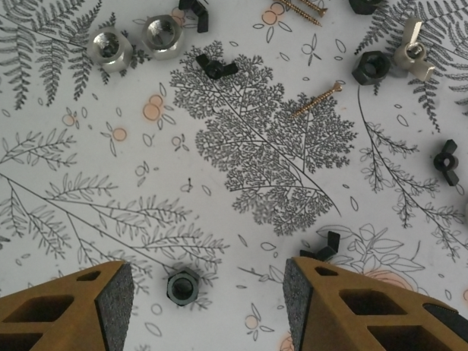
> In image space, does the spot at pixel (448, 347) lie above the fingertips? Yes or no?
No.
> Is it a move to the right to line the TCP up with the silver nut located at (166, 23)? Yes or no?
no
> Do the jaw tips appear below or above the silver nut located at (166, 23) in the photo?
In the photo, the jaw tips are below the silver nut located at (166, 23).
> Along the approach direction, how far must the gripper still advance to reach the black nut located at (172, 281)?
It's 5.2 centimeters.
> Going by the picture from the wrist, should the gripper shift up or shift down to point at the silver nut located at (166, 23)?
Nudge it up.
